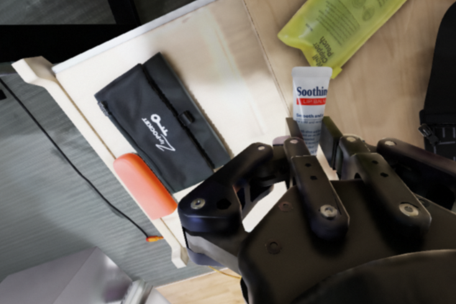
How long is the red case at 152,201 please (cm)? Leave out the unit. 11
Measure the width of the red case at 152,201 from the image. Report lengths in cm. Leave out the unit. 4
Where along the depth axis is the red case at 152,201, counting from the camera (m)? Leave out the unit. 0.34
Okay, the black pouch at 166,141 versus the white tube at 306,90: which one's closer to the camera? white tube
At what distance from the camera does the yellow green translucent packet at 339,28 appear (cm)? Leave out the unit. 17
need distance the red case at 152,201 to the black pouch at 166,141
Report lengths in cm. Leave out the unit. 11
